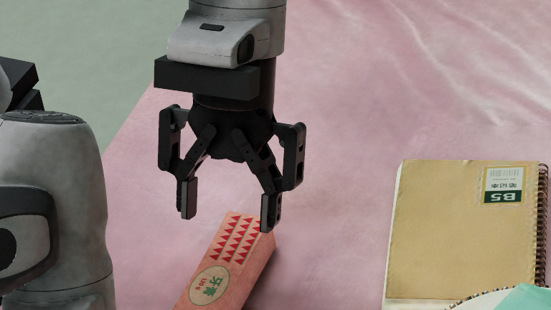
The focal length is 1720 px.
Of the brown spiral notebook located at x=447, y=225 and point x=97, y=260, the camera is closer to point x=97, y=260.
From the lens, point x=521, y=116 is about 5.9 ft away.
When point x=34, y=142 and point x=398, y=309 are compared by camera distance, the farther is point x=398, y=309.
